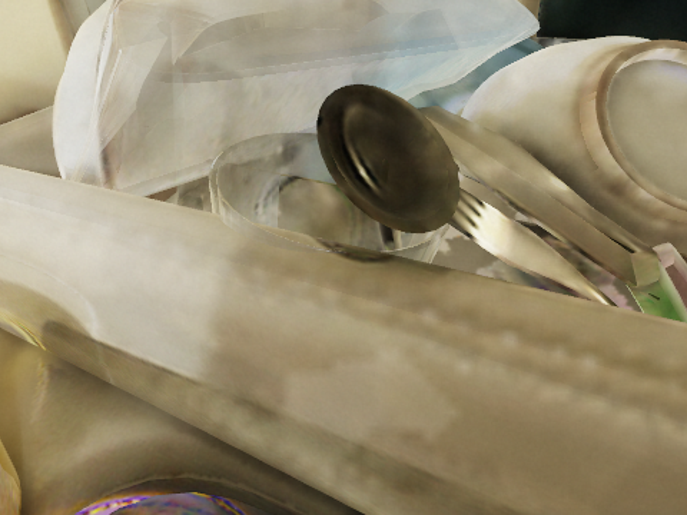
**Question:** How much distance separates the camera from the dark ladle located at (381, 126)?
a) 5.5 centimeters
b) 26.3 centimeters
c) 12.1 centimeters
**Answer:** c

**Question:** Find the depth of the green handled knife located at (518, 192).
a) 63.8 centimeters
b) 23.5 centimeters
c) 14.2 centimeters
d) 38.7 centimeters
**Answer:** c

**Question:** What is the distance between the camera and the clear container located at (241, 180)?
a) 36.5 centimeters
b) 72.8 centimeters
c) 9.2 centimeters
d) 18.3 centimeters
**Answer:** d

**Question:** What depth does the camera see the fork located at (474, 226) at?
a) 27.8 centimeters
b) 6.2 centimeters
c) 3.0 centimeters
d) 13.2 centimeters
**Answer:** d

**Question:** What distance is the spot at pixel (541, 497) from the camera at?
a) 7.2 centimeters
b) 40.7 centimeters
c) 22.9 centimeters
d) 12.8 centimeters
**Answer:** d

